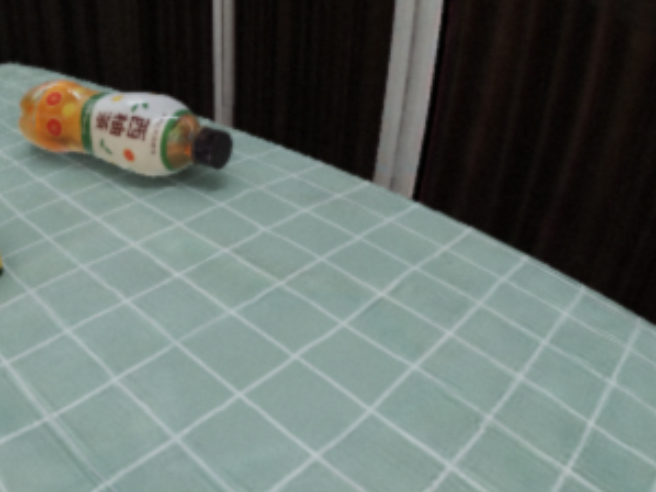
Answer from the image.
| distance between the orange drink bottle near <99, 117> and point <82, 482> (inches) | 11.7 |
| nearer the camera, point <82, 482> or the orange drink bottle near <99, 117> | point <82, 482> |
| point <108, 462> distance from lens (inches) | 8.2 |
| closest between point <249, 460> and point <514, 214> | point <249, 460> |
